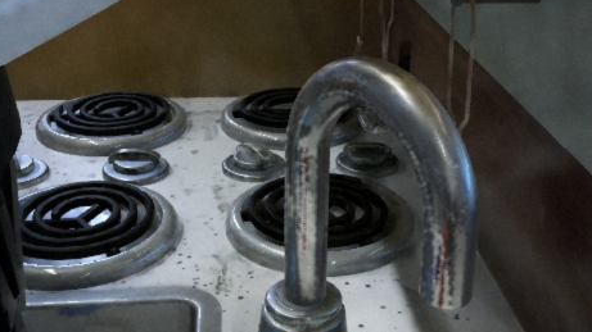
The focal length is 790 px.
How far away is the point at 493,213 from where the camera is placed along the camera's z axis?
0.502 m

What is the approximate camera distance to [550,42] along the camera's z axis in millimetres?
342

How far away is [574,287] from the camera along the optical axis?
38.5 centimetres

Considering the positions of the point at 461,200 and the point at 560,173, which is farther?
the point at 560,173

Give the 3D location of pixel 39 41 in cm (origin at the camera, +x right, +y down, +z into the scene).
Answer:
(-5.2, -2.5, 16.1)

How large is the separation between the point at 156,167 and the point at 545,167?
33.5 centimetres

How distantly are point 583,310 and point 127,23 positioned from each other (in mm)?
544

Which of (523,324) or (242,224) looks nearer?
(523,324)

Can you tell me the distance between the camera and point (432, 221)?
0.259 m

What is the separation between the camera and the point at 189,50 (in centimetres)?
79.2

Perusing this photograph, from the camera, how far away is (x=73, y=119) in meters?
0.705

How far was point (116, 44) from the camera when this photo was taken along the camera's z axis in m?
0.783

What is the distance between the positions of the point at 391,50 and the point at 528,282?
403 mm

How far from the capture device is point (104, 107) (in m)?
0.743

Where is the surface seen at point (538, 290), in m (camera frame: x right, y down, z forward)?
(0.134, 0.069, 0.432)

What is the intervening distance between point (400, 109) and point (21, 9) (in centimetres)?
13.8

